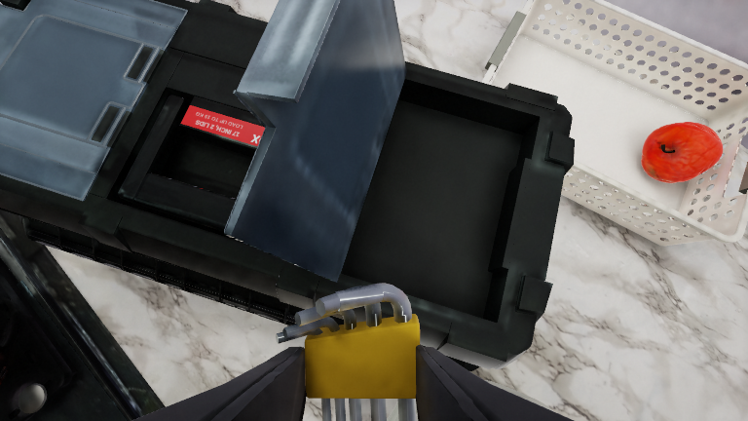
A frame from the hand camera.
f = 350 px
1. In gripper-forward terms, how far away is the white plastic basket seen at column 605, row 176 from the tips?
0.248 metres
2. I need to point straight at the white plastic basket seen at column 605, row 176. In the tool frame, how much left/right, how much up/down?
0.232 metres to the right / 0.066 metres down
